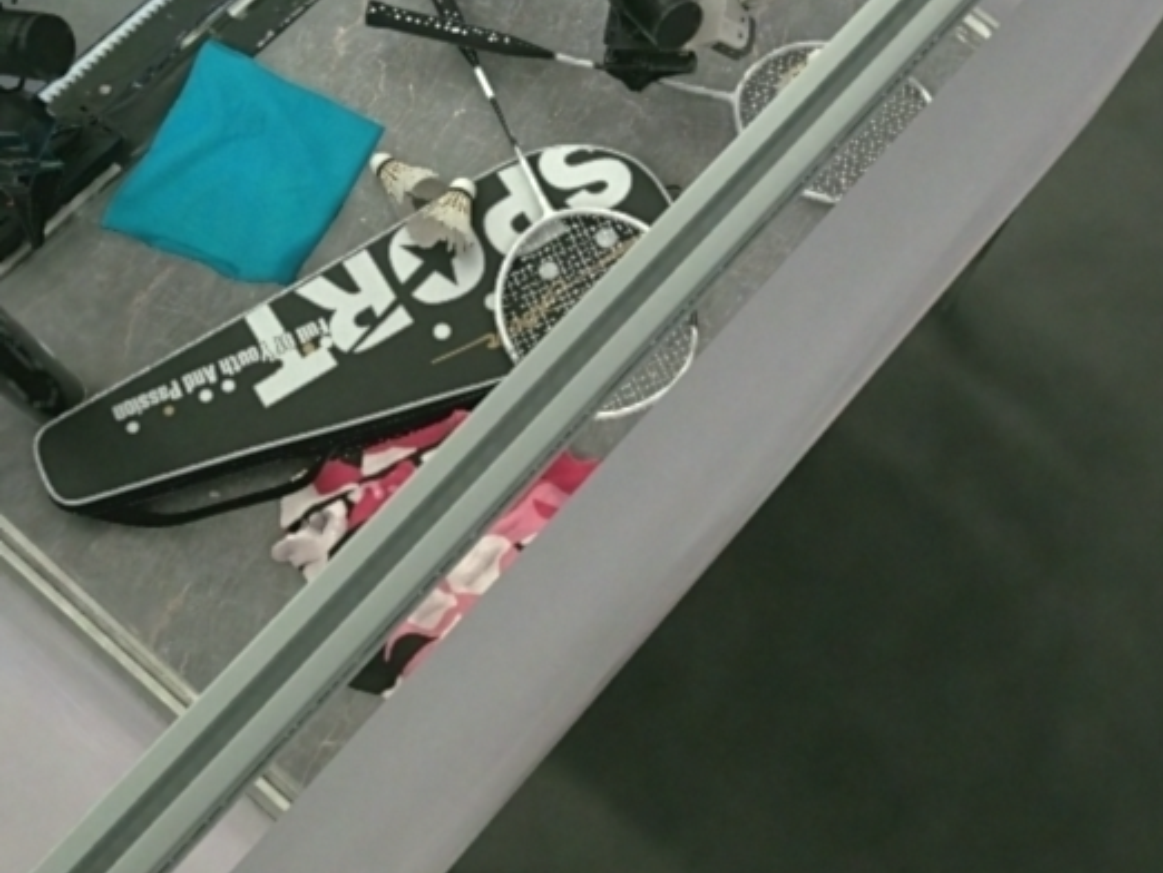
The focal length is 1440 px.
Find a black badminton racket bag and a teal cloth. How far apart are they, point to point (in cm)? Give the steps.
Black badminton racket bag: pixel (373, 344), depth ~ 149.2 cm
Teal cloth: pixel (230, 183), depth ~ 157.0 cm
Difference across the image ~ 24.8 cm
Depth difference = 157.0 - 149.2 = 7.8 cm
Straight-line distance = sqrt(difference across the image**2 + depth difference**2) = sqrt(24.8**2 + 7.8**2) = 26.0 cm
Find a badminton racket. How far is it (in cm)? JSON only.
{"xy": [524, 50], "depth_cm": 159.4}
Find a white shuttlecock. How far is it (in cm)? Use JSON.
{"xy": [382, 165], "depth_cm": 157.0}
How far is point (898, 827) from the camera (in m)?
2.173
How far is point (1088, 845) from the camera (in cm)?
218.9
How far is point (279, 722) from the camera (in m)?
0.494
